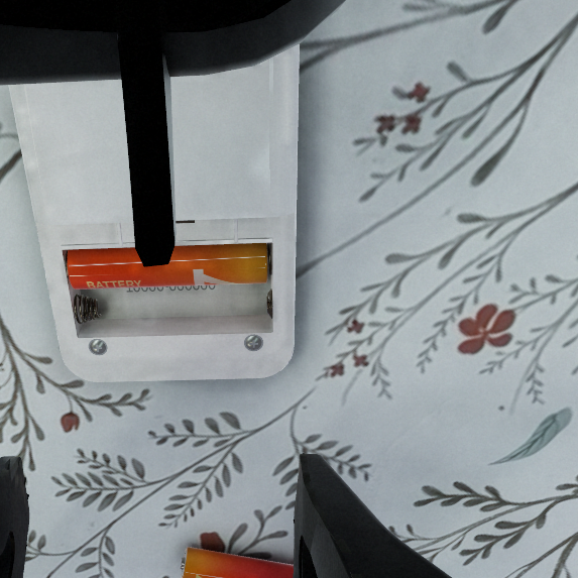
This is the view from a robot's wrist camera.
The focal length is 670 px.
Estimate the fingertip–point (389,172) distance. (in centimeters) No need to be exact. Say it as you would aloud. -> nine centimetres
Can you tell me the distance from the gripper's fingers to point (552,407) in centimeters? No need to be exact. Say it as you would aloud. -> twelve centimetres
